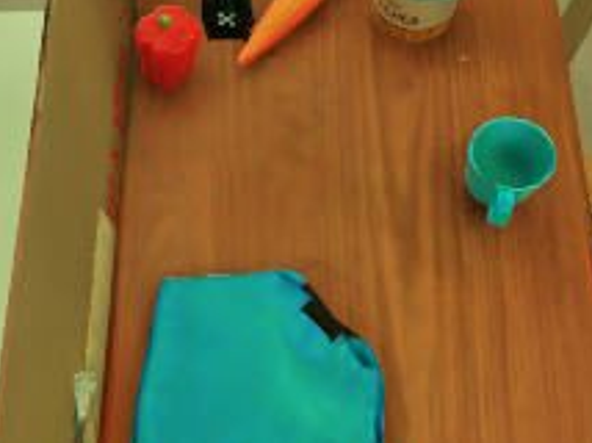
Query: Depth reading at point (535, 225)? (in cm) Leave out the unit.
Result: 61.6
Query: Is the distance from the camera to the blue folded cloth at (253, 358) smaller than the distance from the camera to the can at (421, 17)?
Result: yes
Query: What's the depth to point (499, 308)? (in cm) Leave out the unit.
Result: 58.7
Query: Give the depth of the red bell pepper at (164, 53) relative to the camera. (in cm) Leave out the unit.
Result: 60.6
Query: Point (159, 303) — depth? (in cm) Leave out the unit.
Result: 56.2
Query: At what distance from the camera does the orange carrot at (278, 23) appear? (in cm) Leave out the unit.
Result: 66.1
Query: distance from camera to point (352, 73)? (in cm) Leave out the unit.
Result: 66.6
